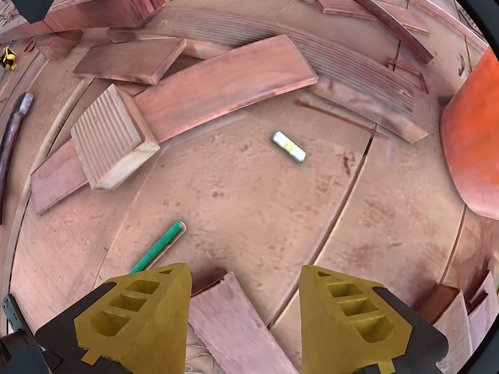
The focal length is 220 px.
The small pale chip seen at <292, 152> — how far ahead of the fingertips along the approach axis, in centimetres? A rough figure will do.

About 14 cm

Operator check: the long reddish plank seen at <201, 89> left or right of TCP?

Left

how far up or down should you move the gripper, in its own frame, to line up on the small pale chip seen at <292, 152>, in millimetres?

14 mm up

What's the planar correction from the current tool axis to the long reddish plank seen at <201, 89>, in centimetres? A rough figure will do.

5 cm to the left, 8 cm up

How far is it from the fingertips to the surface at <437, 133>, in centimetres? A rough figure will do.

About 33 cm

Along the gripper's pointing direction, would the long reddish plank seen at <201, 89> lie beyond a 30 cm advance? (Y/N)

N

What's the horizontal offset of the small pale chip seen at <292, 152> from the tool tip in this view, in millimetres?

44 mm to the right

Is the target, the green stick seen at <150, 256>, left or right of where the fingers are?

Left

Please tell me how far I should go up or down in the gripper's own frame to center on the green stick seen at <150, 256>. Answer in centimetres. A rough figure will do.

8 cm down

